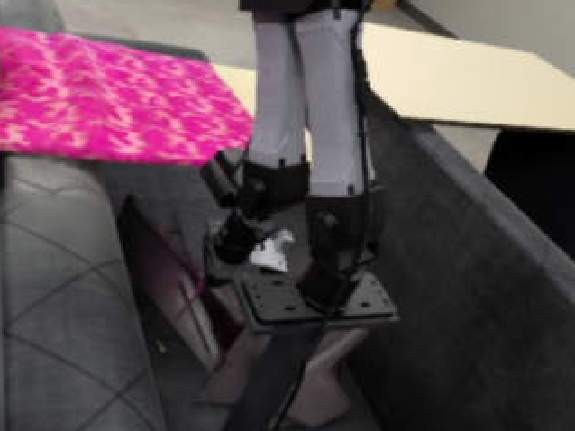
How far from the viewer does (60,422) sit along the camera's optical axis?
466 millimetres

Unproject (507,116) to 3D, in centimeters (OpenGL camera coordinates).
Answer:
(57.4, 26.1, -149.1)

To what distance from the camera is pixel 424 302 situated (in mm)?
1220

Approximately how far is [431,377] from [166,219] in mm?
697

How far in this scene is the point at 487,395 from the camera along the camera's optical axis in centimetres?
107.6

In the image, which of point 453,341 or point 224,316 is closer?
point 224,316

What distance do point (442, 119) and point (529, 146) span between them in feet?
3.236

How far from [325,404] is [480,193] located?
514 mm

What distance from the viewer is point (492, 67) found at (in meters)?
1.864

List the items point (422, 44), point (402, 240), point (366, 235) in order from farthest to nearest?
point (422, 44) → point (402, 240) → point (366, 235)

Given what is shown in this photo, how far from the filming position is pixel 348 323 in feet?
2.218

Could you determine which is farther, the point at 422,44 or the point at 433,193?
the point at 422,44

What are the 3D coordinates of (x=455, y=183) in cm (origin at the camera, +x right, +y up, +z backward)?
(34.1, 6.7, -115.5)

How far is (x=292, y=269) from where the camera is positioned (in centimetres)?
132.7

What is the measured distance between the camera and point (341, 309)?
0.663 meters

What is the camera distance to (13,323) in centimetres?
52.5

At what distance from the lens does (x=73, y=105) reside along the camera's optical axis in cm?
80.6

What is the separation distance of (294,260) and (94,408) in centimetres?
88.9

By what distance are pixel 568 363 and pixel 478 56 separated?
1.264m

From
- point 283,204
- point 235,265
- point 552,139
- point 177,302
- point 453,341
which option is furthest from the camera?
point 552,139

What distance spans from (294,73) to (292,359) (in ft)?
1.205

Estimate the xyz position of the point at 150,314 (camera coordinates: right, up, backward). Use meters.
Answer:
(-0.274, -0.198, -1.067)

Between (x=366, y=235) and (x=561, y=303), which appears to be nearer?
(x=366, y=235)
